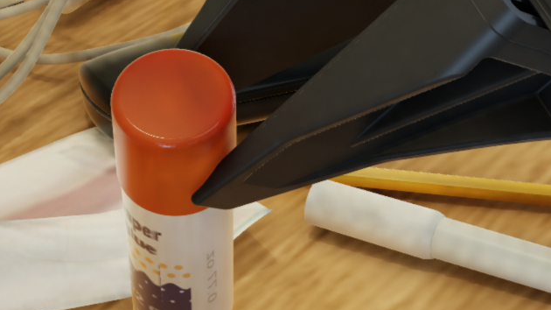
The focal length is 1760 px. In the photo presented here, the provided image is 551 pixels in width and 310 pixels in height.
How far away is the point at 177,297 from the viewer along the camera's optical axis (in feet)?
1.373

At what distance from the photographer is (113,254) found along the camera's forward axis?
56.0 cm

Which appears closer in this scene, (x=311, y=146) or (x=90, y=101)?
(x=311, y=146)

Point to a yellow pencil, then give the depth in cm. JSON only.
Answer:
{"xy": [470, 186], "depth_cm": 60.2}

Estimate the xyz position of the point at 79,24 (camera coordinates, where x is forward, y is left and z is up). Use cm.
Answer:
(71.5, 8.0, 5.3)

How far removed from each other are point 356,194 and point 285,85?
0.067m

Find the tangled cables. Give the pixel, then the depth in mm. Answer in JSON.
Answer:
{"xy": [10, 61], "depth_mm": 635}

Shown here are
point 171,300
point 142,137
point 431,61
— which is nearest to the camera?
point 431,61

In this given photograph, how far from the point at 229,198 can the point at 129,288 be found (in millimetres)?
177

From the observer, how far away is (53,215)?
0.592 meters

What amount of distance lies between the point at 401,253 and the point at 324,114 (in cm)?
22.9

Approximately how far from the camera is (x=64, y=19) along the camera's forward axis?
719 millimetres

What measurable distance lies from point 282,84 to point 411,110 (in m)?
0.258

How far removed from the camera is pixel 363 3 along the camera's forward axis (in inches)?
15.83

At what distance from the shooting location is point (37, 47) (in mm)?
641

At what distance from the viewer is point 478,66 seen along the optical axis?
363 millimetres

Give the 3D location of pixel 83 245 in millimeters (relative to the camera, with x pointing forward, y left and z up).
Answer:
(559, 61, -29)

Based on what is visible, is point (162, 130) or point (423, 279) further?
point (423, 279)

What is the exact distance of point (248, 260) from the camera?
57.8 cm
